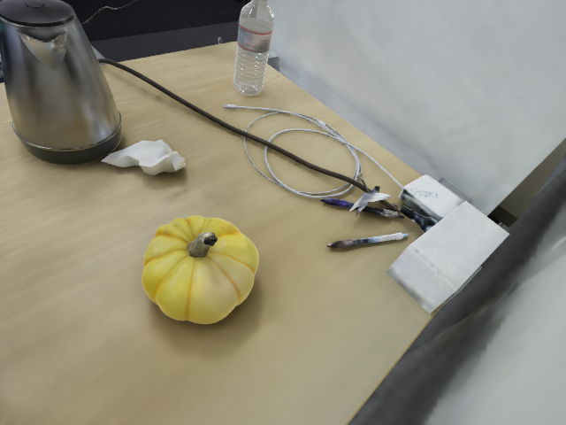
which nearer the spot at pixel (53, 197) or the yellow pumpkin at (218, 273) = The yellow pumpkin at (218, 273)
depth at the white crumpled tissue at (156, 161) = 502 mm
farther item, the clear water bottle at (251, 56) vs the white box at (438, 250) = The clear water bottle
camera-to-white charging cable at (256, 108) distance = 689 mm
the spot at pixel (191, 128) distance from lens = 615 mm
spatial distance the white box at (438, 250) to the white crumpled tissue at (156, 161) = 413 mm
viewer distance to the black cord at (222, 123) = 626 mm
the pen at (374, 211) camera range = 559 mm
